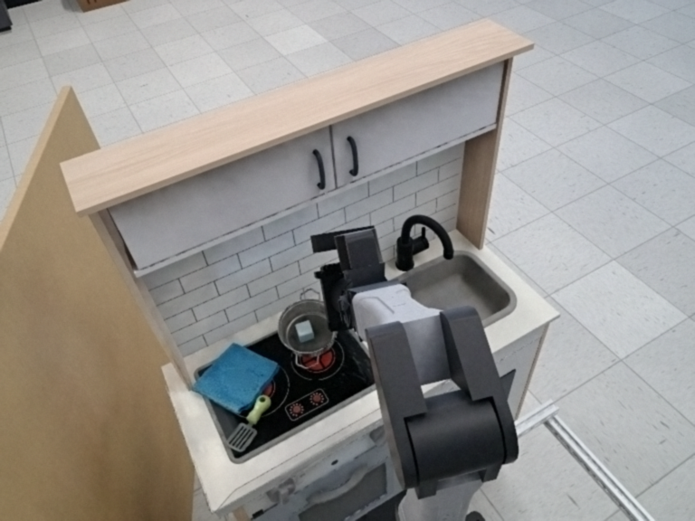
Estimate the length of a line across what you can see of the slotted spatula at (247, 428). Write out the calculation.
Actual size ≈ 9.2 cm
Opposite edges: (233, 449), (269, 398)
Size in the image = sqrt((269 - 233)^2 + (449 - 398)^2) = 62 px
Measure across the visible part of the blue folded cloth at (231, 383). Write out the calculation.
Actual size ≈ 10.7 cm
Opposite edges: (217, 403), (255, 352)
Size in the image = sqrt((255 - 217)^2 + (403 - 352)^2) = 64 px
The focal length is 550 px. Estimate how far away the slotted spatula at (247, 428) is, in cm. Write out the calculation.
Distance = focal length * actual size / size in the image = 550 * 9.2 / 62 = 81.6 cm
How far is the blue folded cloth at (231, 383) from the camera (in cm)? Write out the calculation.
Distance = focal length * actual size / size in the image = 550 * 10.7 / 64 = 92.0 cm
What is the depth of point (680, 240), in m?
2.005
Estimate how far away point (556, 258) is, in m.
1.984
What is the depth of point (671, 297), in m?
1.833
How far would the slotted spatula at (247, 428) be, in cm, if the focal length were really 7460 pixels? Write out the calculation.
Distance = focal length * actual size / size in the image = 7460 * 9.2 / 62 = 1107.0 cm
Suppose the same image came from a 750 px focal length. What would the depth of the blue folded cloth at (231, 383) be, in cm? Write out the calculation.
Distance = focal length * actual size / size in the image = 750 * 10.7 / 64 = 125.4 cm
